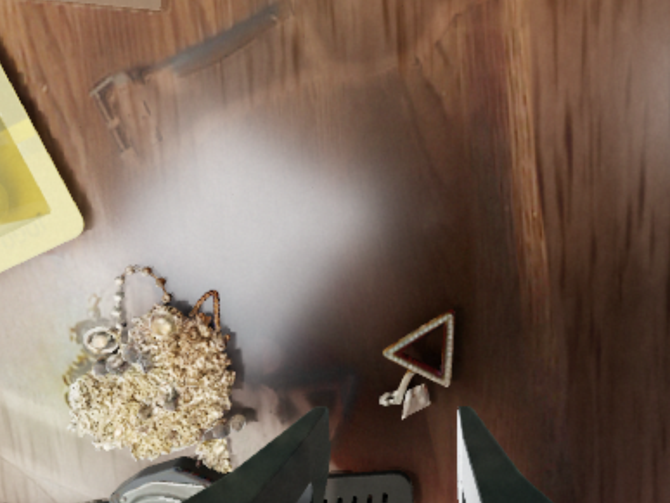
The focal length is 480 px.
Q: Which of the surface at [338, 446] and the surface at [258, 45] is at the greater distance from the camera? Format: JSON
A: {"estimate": "surface at [338, 446]"}
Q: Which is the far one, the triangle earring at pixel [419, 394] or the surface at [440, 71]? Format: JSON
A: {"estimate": "triangle earring at pixel [419, 394]"}
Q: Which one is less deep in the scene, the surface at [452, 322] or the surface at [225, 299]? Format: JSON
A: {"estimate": "surface at [452, 322]"}
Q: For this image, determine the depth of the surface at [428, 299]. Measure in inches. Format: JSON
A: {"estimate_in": 5.9}
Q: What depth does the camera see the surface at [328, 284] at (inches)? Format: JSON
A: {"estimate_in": 6.2}
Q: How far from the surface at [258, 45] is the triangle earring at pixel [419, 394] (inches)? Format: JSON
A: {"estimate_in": 4.5}
